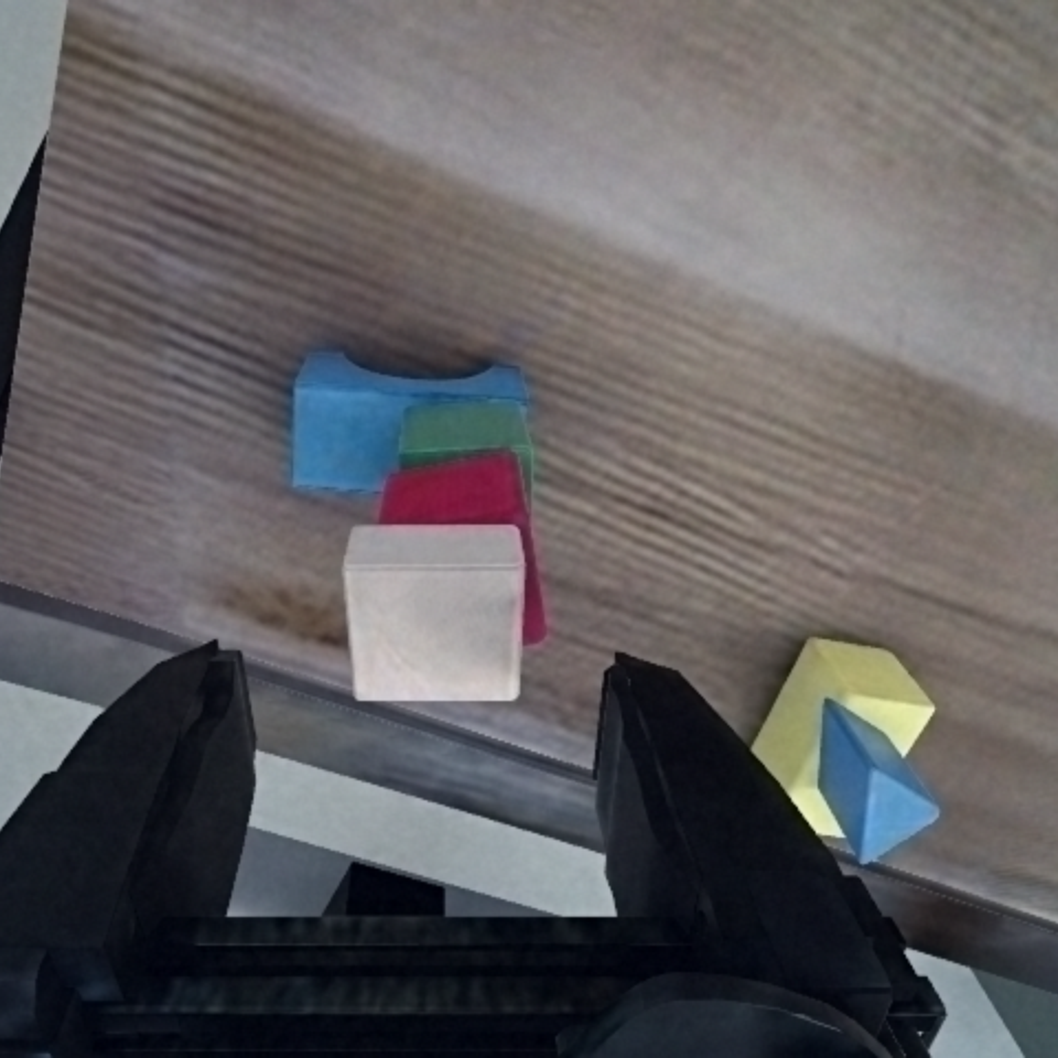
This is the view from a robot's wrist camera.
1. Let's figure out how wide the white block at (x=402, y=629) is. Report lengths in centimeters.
3.0 centimeters
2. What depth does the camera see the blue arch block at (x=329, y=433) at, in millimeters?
194 millimeters
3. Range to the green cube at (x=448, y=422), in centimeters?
17.7 centimeters
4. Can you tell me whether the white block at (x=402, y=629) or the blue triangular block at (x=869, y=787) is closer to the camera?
The white block
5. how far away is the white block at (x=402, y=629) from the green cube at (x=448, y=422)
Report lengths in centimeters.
6.3 centimeters
